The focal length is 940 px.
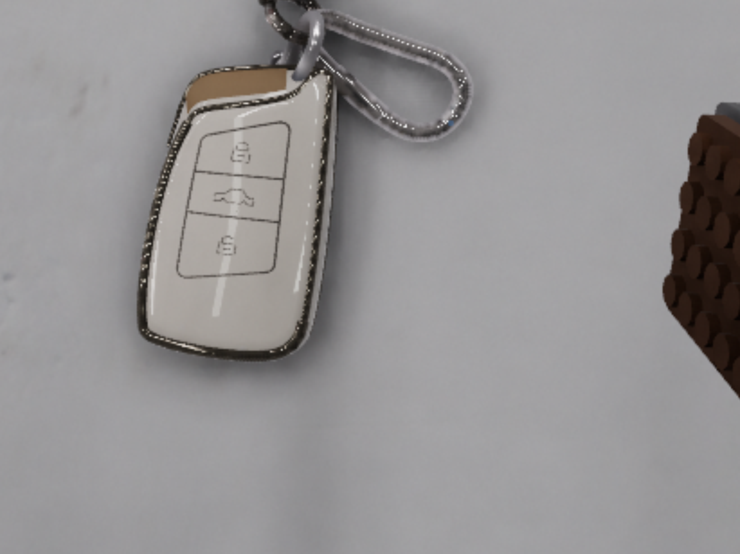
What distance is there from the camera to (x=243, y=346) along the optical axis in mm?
215

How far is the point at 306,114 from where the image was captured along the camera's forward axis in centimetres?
20.5

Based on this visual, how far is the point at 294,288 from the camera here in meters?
0.212

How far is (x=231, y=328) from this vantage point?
0.213 meters

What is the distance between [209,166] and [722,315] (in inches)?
5.59

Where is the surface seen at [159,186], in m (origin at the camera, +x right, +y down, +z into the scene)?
(-0.048, -0.021, 0.209)

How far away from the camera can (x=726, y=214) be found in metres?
0.081

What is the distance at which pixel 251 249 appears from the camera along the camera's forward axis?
0.209 meters

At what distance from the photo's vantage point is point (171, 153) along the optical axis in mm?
207

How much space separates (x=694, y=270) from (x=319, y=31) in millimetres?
129

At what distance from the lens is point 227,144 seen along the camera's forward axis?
0.205m

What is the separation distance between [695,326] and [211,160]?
139mm

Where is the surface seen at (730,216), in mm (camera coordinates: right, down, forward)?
(30, -5, 81)
